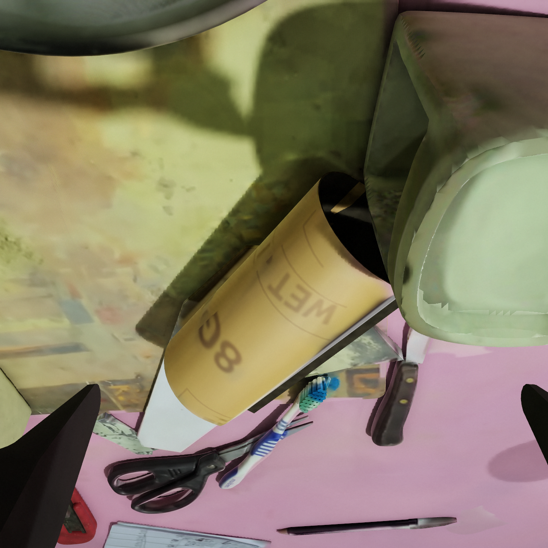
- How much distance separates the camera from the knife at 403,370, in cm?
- Depth: 33.9cm.
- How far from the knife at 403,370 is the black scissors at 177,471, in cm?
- 20.9cm or so.
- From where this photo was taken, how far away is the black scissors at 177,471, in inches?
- Close to 17.2in.
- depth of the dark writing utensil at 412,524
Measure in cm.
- Roughly 52.4cm.
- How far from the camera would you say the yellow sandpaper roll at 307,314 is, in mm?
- The camera is 226mm from the yellow sandpaper roll at 307,314.
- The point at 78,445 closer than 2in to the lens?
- Nope
